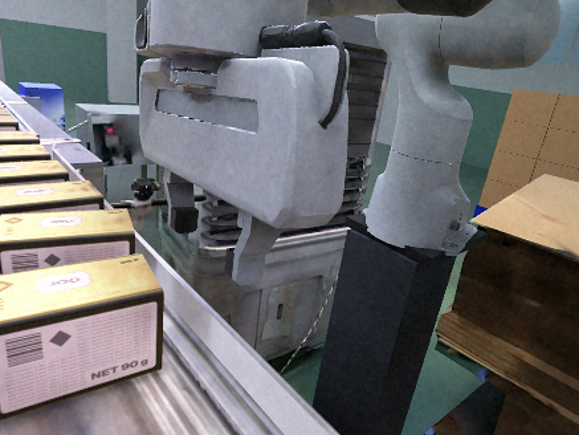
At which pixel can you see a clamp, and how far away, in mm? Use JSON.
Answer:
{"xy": [145, 203], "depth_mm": 616}

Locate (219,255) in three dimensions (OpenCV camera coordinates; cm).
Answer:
(-21.3, 11.4, 121.9)

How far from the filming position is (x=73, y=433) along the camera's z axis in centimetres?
28.6

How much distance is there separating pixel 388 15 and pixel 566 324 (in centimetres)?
65.1

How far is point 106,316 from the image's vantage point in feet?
0.98

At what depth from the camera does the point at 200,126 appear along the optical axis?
230 mm

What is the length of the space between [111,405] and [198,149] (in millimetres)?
215

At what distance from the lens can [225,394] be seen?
0.34 m

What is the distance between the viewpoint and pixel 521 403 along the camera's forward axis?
2.840ft

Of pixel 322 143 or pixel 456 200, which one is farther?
pixel 456 200

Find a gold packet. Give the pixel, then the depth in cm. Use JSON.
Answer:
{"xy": [72, 329], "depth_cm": 28.8}

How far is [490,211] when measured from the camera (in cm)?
89.0

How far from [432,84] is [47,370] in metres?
0.56

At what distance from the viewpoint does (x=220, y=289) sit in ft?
4.22

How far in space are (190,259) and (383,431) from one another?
2.351 feet

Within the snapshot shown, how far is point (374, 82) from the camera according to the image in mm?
1392

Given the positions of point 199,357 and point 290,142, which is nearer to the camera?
point 290,142

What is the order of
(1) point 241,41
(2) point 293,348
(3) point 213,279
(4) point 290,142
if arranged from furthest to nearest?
(2) point 293,348 → (3) point 213,279 → (1) point 241,41 → (4) point 290,142

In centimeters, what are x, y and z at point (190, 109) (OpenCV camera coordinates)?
(-6.2, -6.7, 24.7)
